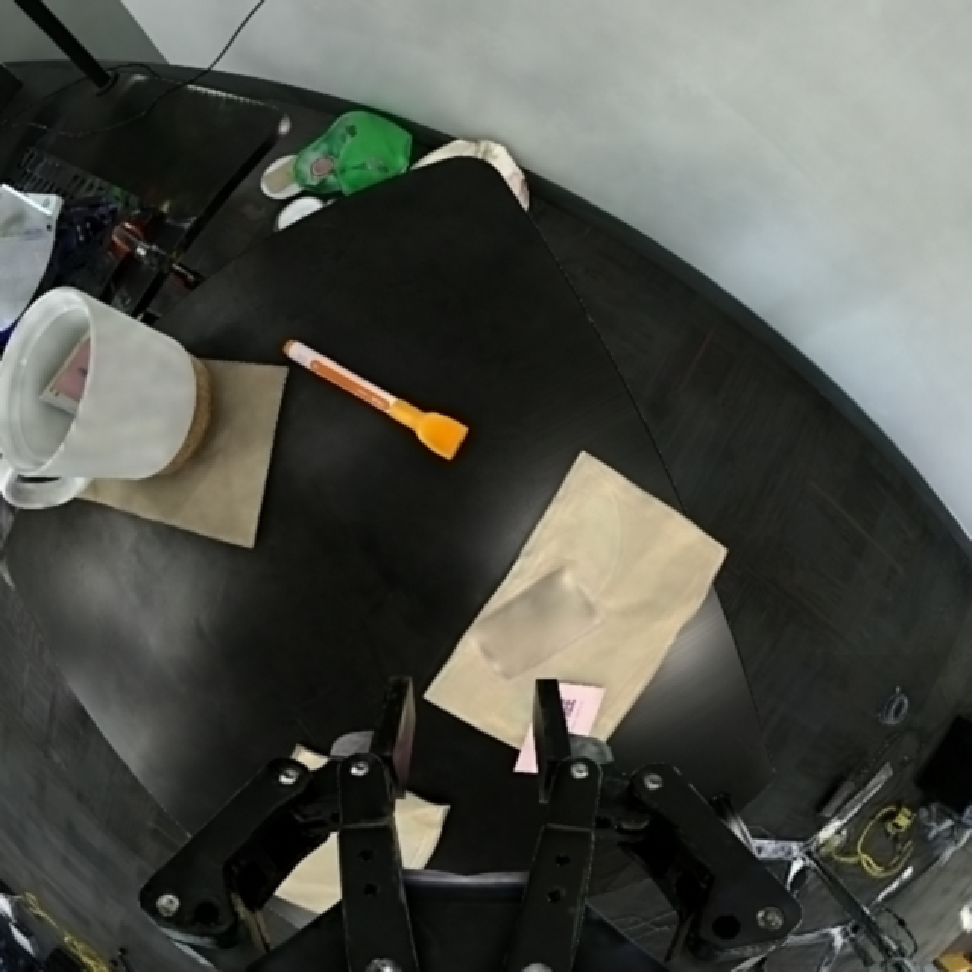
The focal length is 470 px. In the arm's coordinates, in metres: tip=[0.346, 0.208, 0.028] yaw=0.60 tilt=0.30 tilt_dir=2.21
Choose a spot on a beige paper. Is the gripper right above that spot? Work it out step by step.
Beige paper: at (576, 608)
Spot straight below the gripper: (480, 622)
Offset right in the picture ≈ 0.053 m
Offset up in the picture ≈ 0.006 m
Picture right, in the arm's axes = (cos(yaw), sin(yaw)) = (cos(0.60), sin(0.60)) = (0.825, 0.565)
Picture up, in the arm's axes = (-sin(yaw), cos(yaw)) = (-0.565, 0.825)
Move = offset right × picture right + offset up × picture up = 0.053 × (0.825, 0.565) + 0.006 × (-0.565, 0.825) = (0.040, 0.035) m
Goal = tip + move = (0.346, 0.208) + (0.040, 0.035) = (0.386, 0.243) m
Length of the move = √(0.040² + 0.035²) = 0.053 m
Lined up (within 0.02 m)? 0.053 ≥ 0.02, so no
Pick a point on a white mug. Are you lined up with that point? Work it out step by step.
White mug: at (125, 406)
Spot straight below the gripper: (480, 622)
Offset right in the picture ≈ -0.157 m
Offset up in the picture ≈ 0.107 m
Picture right, in the arm's axes = (cos(yaw), sin(yaw)) = (cos(0.60), sin(0.60)) = (0.825, 0.565)
Picture up, in the arm's axes = (-sin(yaw), cos(yaw)) = (-0.565, 0.825)
Move = offset right × picture right + offset up × picture up = -0.157 × (0.825, 0.565) + 0.107 × (-0.565, 0.825) = (-0.190, 0.000) m
Goal = tip + move = (0.346, 0.208) + (-0.190, 0.000) = (0.156, 0.208) m
Length of the move = √((-0.190)² + 0.000²) = 0.190 m
Lined up (within 0.02 m)? 0.190 ≥ 0.02, so no
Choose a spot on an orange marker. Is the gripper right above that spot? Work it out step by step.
Orange marker: at (345, 380)
Spot straight below the gripper: (480, 622)
Offset right in the picture ≈ -0.073 m
Offset up in the picture ≈ 0.131 m
Picture right, in the arm's axes = (cos(yaw), sin(yaw)) = (cos(0.60), sin(0.60)) = (0.825, 0.565)
Picture up, in the arm's axes = (-sin(yaw), cos(yaw)) = (-0.565, 0.825)
Move = offset right × picture right + offset up × picture up = -0.073 × (0.825, 0.565) + 0.131 × (-0.565, 0.825) = (-0.134, 0.067) m
Goal = tip + move = (0.346, 0.208) + (-0.134, 0.067) = (0.212, 0.275) m
Length of the move = √((-0.134)² + 0.067²) = 0.150 m
Lined up (within 0.02 m)? 0.150 ≥ 0.02, so no
